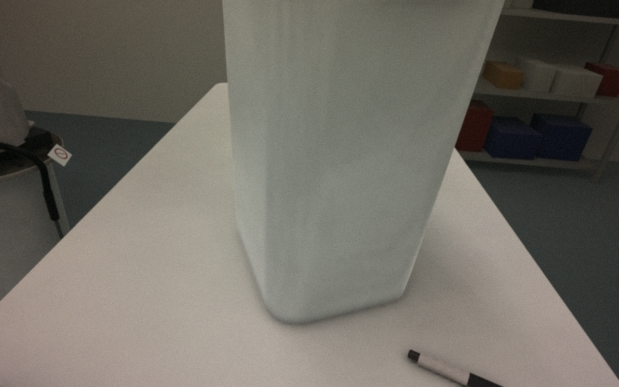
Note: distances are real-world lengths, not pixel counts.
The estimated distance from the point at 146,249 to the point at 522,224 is 79.6 in.
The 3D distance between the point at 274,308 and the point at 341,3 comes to 10.8 in.
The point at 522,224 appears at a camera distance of 79.4 in.
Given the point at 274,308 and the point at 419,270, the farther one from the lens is the point at 419,270.
